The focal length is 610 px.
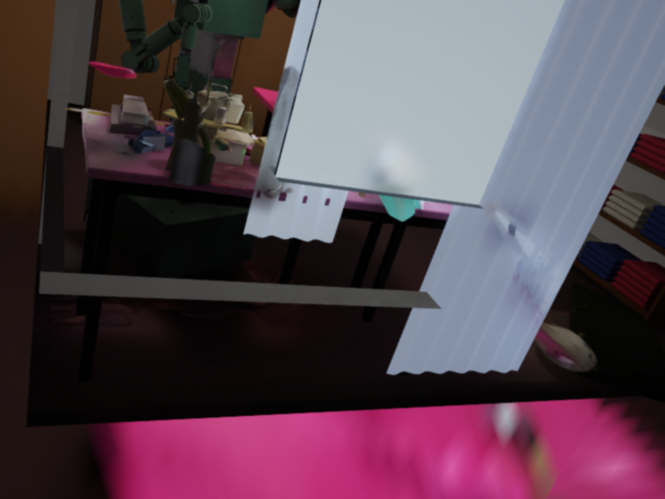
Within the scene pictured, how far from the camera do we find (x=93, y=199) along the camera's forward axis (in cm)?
203.9

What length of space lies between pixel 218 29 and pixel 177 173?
904 mm

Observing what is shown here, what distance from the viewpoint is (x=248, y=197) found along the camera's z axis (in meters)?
1.836

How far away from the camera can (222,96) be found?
1.831 meters

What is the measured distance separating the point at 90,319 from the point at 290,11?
62.15 inches

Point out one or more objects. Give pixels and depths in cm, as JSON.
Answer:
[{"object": "beige-grey box", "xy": [135, 114], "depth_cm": 188.7}]

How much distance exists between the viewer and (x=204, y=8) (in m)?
1.943

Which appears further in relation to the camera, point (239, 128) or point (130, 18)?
point (130, 18)

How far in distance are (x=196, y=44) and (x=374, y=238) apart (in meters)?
1.122

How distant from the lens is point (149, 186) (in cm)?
170.7

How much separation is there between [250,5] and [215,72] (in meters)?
0.289

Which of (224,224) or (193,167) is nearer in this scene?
(193,167)

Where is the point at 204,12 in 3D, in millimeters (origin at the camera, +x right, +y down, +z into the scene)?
(-410, -760, 1943)

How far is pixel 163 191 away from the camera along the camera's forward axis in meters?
1.729

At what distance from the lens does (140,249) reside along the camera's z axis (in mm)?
2500

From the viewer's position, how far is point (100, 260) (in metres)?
1.755

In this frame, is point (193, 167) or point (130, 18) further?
point (130, 18)

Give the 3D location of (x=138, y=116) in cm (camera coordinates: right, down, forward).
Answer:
(-60.5, -41.6, 189.4)
